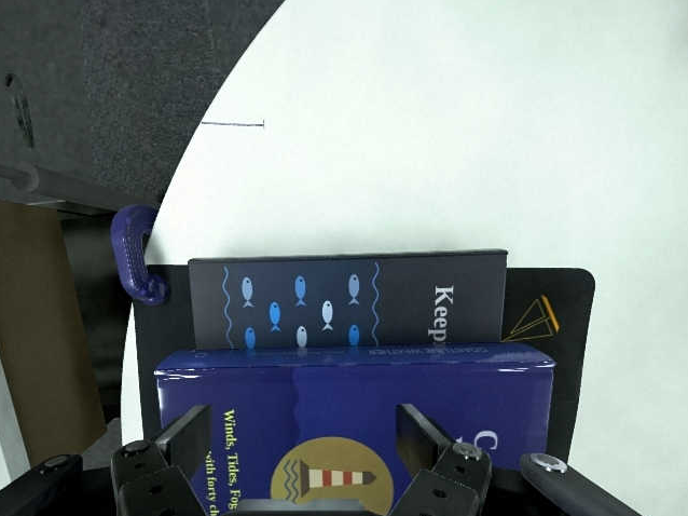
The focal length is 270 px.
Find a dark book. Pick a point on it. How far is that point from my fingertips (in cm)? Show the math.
Where the fingertips would meet: at (303, 414), depth ~ 13.7 cm
Dark book: at (222, 309), depth ~ 20.6 cm
Ahead = object depth - fingertip depth = 20.6 - 13.7 = 6.9 cm
Right of the fingertips ~ -6.3 cm
Down from the fingertips ~ -4.8 cm
Straight-line distance = sqrt(ahead**2 + right**2 + down**2) = sqrt(6.9**2 + (-6.3)**2 + (-4.8)**2) = 10.5 cm
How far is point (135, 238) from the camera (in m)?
0.239
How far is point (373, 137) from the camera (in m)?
0.234
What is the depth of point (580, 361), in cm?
25.8
